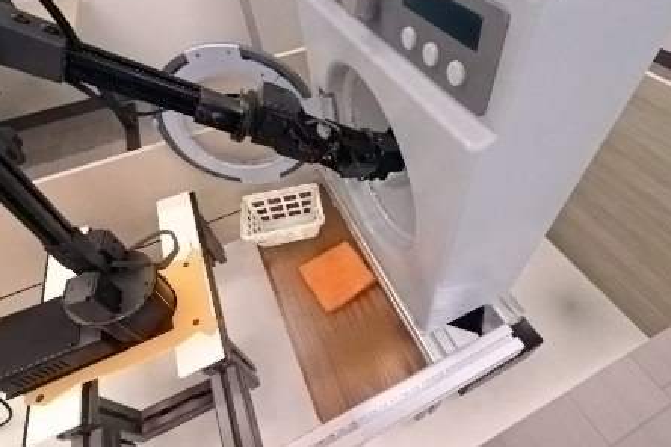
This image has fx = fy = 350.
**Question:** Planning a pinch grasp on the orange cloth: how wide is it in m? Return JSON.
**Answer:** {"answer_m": 0.102}

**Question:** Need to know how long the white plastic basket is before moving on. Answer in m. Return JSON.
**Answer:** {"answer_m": 0.150}

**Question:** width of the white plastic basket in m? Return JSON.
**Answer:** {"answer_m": 0.103}

